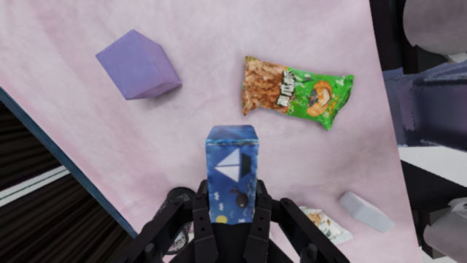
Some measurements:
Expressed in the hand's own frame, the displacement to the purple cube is 5.1 inches left, 6.0 inches up and 2.3 inches forward.
